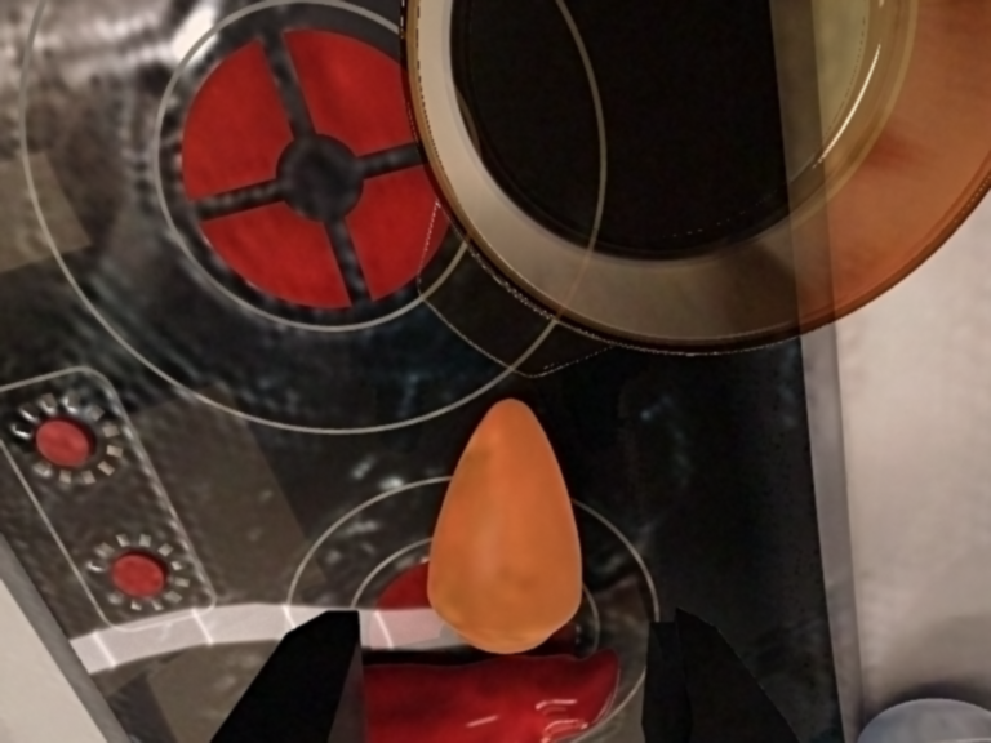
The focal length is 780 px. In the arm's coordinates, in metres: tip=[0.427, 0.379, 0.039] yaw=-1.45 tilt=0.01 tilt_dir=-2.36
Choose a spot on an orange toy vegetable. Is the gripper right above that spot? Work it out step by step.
Orange toy vegetable: pixel (528, 556)
Where the gripper would land: (504, 599)
Error right in the image: about 0.004 m
Error up in the image: about 0.007 m
Image right, in the arm's axes = (cos(yaw), sin(yaw)) = (cos(-1.45), sin(-1.45)) = (0.121, -0.993)
Image up, in the arm's axes = (-sin(yaw), cos(yaw)) = (0.993, 0.121)
Move = error right * image right + error up * image up = 0.004 * (0.121, -0.993) + 0.007 * (0.993, 0.121) = (0.007, -0.003) m
New position = tip + move = (0.427, 0.379) + (0.007, -0.003) = (0.434, 0.376) m
Distance to move = sqrt(0.007^2 + (-0.003)^2) = 0.008 m
Lined up (within 0.02 m)? 0.008 < 0.02, so yes
